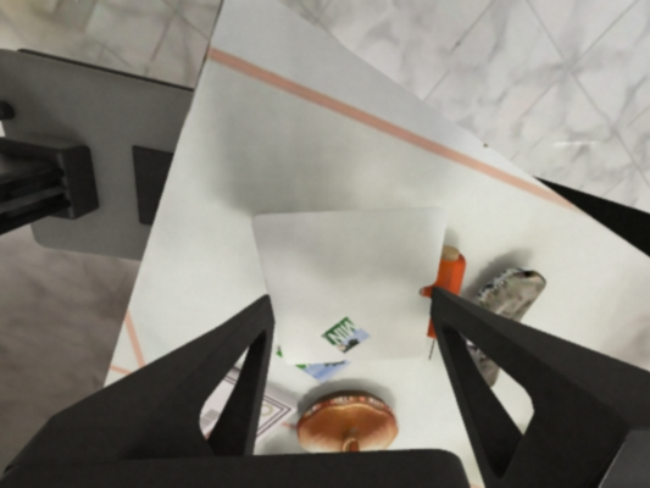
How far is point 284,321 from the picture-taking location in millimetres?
124

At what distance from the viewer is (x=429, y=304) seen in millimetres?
118

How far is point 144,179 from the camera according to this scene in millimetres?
692

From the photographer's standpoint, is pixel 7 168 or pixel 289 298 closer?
pixel 289 298

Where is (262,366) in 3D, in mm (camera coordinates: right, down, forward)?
(-23, 47, 105)

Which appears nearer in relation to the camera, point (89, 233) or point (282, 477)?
point (282, 477)

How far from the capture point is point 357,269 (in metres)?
0.110

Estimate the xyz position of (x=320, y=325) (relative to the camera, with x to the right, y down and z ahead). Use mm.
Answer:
(-1, 37, 125)

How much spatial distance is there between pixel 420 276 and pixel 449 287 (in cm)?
4.6

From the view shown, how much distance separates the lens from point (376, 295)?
11.7 centimetres

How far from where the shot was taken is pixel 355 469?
0.039 meters

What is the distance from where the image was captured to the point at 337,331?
0.580 ft

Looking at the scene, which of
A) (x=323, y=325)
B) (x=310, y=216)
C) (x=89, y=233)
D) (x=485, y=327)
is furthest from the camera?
(x=89, y=233)

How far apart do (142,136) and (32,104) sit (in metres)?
0.217

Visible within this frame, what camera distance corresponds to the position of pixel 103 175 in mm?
692

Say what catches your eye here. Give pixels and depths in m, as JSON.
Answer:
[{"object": "white card", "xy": [383, 247], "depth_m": 0.106}]

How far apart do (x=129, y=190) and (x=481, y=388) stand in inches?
33.02

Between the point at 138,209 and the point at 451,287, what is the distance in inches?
31.50
